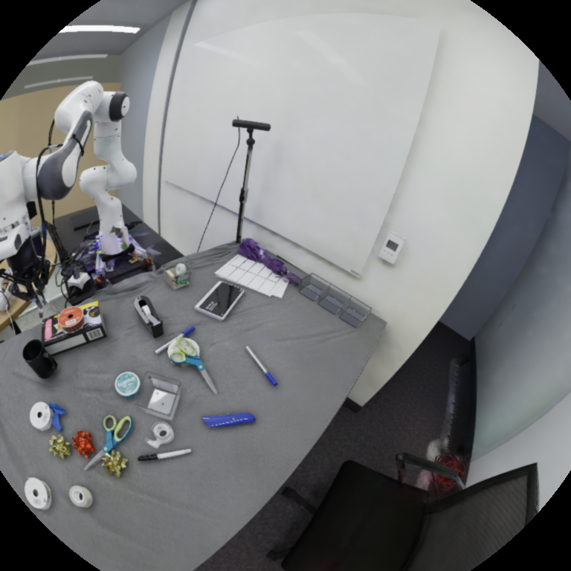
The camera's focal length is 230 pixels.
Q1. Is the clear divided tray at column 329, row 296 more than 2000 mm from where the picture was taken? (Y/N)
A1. N

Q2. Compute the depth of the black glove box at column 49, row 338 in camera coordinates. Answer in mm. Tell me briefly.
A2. 457 mm, roughly.

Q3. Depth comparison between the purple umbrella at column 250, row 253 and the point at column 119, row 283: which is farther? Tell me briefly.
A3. The purple umbrella at column 250, row 253 sits farther back.

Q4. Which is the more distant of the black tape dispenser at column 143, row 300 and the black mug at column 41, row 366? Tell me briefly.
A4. The black tape dispenser is deeper.

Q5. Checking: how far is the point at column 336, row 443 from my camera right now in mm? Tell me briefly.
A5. Depth: 1149 mm.

